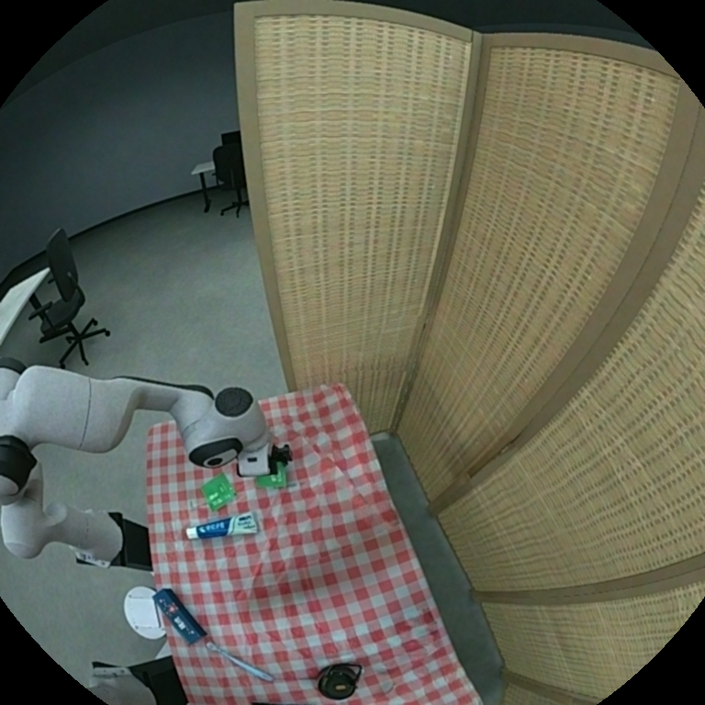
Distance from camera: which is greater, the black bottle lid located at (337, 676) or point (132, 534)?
Point (132, 534).
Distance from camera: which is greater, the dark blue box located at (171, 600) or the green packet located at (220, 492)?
The green packet.
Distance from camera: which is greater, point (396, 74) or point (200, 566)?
Point (200, 566).
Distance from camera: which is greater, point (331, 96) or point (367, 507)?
Point (367, 507).
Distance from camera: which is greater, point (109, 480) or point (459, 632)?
Point (109, 480).
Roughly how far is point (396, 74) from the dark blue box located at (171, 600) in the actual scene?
~50.3 inches.
